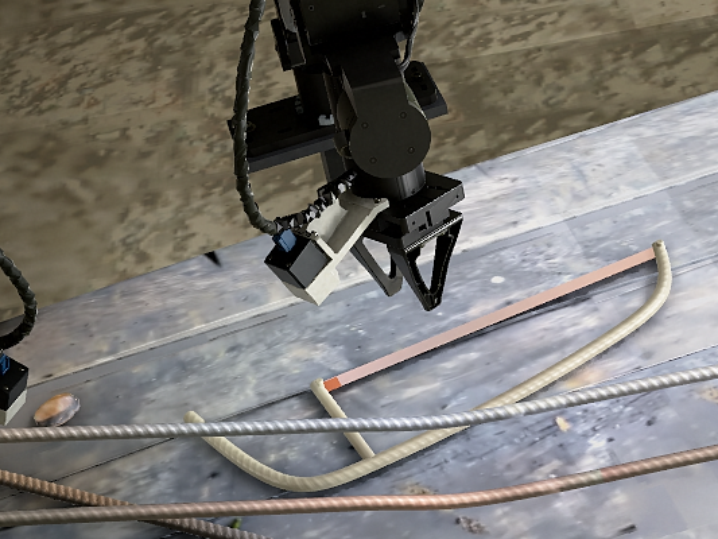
Which is closer to where the photo was taken from, the surface at (x=19, y=421) or the surface at (x=395, y=111)? -> the surface at (x=395, y=111)
What's the distance from my viewpoint to the long ribbed rod at (x=58, y=491) in meters? -> 1.48 m
Estimate depth: the surface at (x=301, y=146). Report lengths in meters. -> 1.80 m
The surface at (x=707, y=487) — depth in meters? -> 1.38 m
